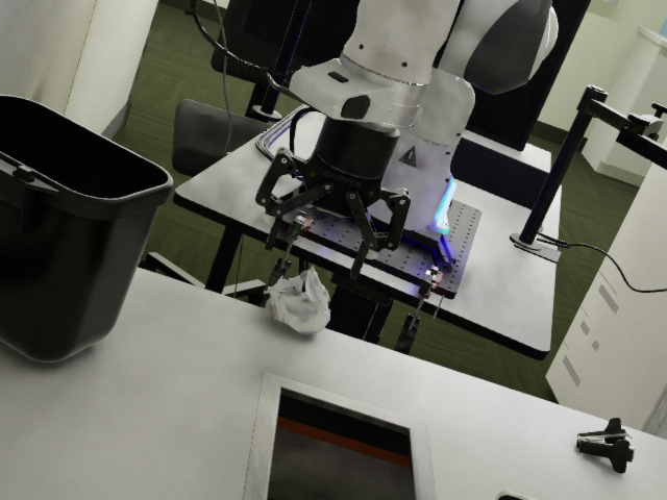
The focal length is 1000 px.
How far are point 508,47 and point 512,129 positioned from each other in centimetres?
114.9

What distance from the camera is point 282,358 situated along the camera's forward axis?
97.6 centimetres

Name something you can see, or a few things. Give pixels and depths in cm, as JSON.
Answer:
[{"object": "white crumpled paper", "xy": [302, 314], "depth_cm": 101.5}, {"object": "black staple remover", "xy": [612, 448], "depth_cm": 100.2}]

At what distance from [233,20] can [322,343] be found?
5.858ft

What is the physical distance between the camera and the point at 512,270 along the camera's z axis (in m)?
1.684

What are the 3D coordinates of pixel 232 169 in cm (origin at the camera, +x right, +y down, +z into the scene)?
(-16.8, -13.5, 165.7)

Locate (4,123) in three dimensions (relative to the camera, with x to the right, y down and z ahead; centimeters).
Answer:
(-29.4, -11.3, 88.4)

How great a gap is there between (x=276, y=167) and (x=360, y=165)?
8.6 centimetres

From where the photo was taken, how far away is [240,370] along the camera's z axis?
0.928 meters

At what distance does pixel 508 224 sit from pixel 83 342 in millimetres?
1217

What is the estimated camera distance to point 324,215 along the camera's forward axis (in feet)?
5.087

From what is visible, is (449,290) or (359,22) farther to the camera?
(449,290)

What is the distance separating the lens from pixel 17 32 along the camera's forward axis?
1911mm

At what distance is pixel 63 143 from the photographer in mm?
881

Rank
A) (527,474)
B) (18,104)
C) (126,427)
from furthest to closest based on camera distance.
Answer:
1. (527,474)
2. (18,104)
3. (126,427)

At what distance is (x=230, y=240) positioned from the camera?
267.0cm

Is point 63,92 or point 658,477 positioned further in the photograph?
point 63,92

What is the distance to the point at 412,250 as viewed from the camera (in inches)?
61.65
